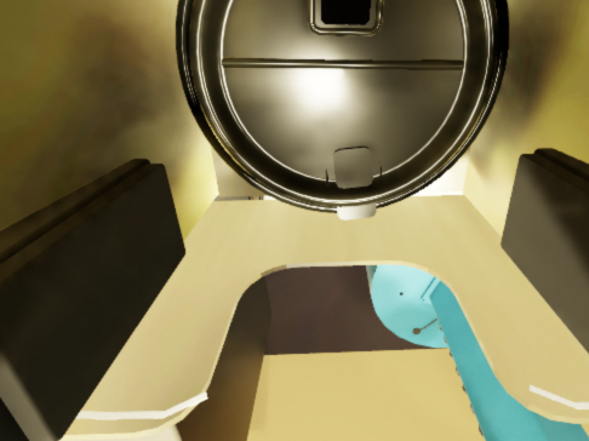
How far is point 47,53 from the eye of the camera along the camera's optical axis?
0.188 feet

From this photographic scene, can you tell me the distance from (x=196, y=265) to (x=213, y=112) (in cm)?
4.3

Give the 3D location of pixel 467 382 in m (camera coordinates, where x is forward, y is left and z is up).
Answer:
(0.808, -0.422, -0.389)

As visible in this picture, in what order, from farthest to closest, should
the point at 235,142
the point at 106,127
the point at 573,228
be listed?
the point at 235,142 > the point at 106,127 > the point at 573,228

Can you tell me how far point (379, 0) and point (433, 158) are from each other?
4.2 cm

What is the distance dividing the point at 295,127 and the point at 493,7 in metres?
0.056

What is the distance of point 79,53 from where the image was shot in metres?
0.064

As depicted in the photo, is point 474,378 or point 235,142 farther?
point 474,378

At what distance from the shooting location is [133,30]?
0.262 ft

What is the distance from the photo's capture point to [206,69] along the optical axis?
0.278ft

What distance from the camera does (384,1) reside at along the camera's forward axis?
2.96 inches

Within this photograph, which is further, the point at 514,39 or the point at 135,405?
the point at 514,39

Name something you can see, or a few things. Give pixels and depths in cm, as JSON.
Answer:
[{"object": "black flip tab lid", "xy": [389, 22], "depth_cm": 7.7}]

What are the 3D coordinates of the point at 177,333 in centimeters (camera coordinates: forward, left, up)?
(7.8, 2.4, -2.4)

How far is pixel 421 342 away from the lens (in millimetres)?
1204

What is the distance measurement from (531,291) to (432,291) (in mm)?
1092

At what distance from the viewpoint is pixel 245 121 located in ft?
0.307

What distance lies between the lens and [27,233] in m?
0.047
